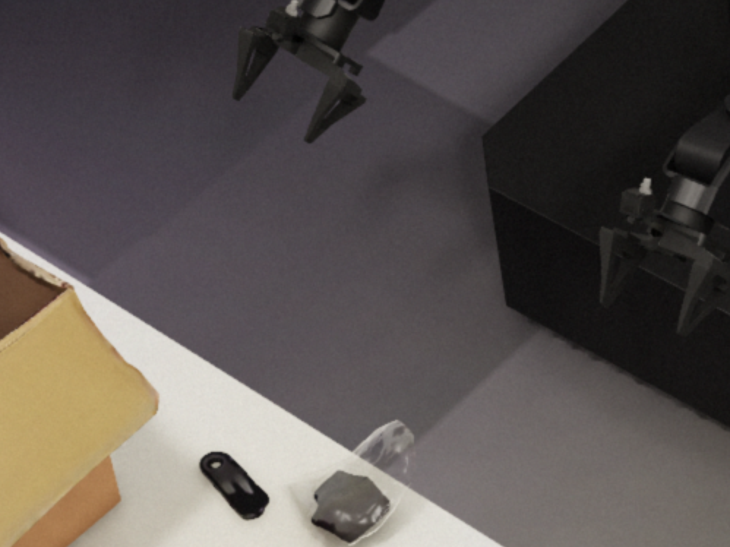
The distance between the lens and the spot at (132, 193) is 561cm.
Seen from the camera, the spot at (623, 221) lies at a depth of 512cm.
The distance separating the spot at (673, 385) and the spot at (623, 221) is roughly 21cm.
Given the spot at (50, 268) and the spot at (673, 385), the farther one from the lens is the spot at (673, 385).
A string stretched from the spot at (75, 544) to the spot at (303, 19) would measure 78cm.
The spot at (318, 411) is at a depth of 531cm.
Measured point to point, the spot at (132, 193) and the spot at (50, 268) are 112cm apart.
